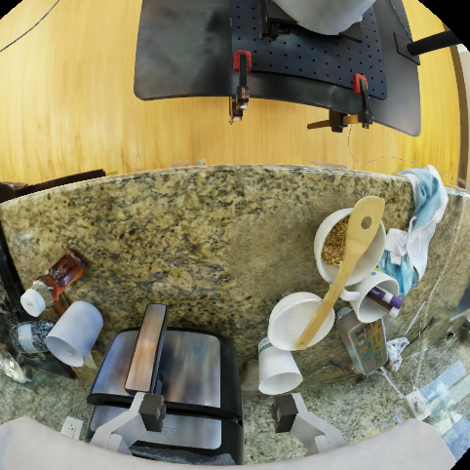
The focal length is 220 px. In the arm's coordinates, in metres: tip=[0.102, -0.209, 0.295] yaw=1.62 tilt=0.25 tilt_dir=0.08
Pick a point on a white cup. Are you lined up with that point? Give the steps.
White cup: pixel (73, 333)
Where the gripper would land: (218, 234)
Error right in the picture ~ -0.264 m
Error up in the picture ~ -0.146 m
Picture right, in the arm's axes = (cos(yaw), sin(yaw)) = (cos(1.62), sin(1.62)) = (-0.049, 0.999)
Picture up, in the arm's axes = (-sin(yaw), cos(yaw)) = (-0.999, -0.049)
Move = error right * picture right + error up * picture up = -0.264 * (-0.049, 0.999) + (-0.146) * (-0.999, -0.049) = (0.159, -0.257) m
Target = tip + move = (0.102, -0.209) + (0.159, -0.257) = (0.261, -0.466) m
Distance to move = sqrt(0.159**2 + (-0.257)**2) = 0.302 m
Lined up (within 0.02 m)? 0.302 >= 0.02, so no
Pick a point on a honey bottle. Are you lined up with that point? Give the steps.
Honey bottle: pixel (64, 276)
Where the gripper would land: (218, 234)
Error right in the picture ~ -0.250 m
Error up in the picture ~ -0.039 m
Picture right, in the arm's axes = (cos(yaw), sin(yaw)) = (cos(1.62), sin(1.62)) = (-0.049, 0.999)
Picture up, in the arm's axes = (-sin(yaw), cos(yaw)) = (-0.999, -0.049)
Move = error right * picture right + error up * picture up = -0.250 * (-0.049, 0.999) + (-0.039) * (-0.999, -0.049) = (0.051, -0.248) m
Target = tip + move = (0.102, -0.209) + (0.051, -0.248) = (0.153, -0.457) m
Distance to move = sqrt(0.051**2 + (-0.248)**2) = 0.253 m
Lined up (within 0.02 m)? 0.253 >= 0.02, so no
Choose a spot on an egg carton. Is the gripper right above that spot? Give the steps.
Egg carton: pixel (361, 345)
Where the gripper would land: (218, 234)
Error right in the picture ~ 0.314 m
Error up in the picture ~ -0.232 m
Picture right, in the arm's axes = (cos(yaw), sin(yaw)) = (cos(1.62), sin(1.62)) = (-0.049, 0.999)
Picture up, in the arm's axes = (-sin(yaw), cos(yaw)) = (-0.999, -0.049)
Move = error right * picture right + error up * picture up = 0.314 * (-0.049, 0.999) + (-0.232) * (-0.999, -0.049) = (0.216, 0.325) m
Target = tip + move = (0.102, -0.209) + (0.216, 0.325) = (0.318, 0.116) m
Distance to move = sqrt(0.216**2 + 0.325**2) = 0.390 m
Lined up (within 0.02 m)? 0.390 >= 0.02, so no
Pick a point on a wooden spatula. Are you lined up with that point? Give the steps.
Wooden spatula: pixel (355, 249)
Where the gripper would land: (218, 234)
Error right in the picture ~ 0.202 m
Error up in the picture ~ 0.005 m, ignoring height (the point only appears below the landing spot because of the viewpoint)
Picture right, in the arm's axes = (cos(yaw), sin(yaw)) = (cos(1.62), sin(1.62)) = (-0.049, 0.999)
Picture up, in the arm's axes = (-sin(yaw), cos(yaw)) = (-0.999, -0.049)
Move = error right * picture right + error up * picture up = 0.202 * (-0.049, 0.999) + 0.005 * (-0.999, -0.049) = (-0.015, 0.202) m
Target = tip + move = (0.102, -0.209) + (-0.015, 0.202) = (0.087, -0.007) m
Distance to move = sqrt((-0.015)**2 + 0.202**2) = 0.203 m
Lined up (within 0.02 m)? 0.203 >= 0.02, so no
